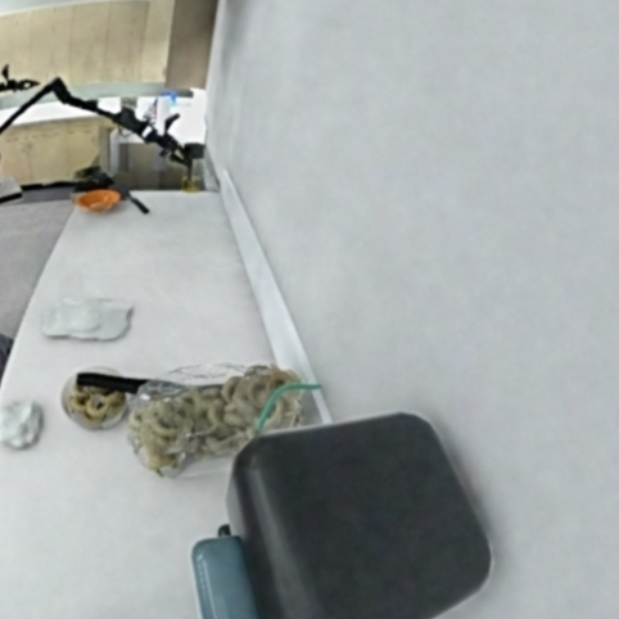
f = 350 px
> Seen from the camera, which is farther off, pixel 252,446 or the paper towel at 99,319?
the paper towel at 99,319
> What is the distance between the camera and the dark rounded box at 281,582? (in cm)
16 centimetres
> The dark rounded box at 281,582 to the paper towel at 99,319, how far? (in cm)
67 centimetres
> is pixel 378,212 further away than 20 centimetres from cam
yes
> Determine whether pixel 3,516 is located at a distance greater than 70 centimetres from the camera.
no
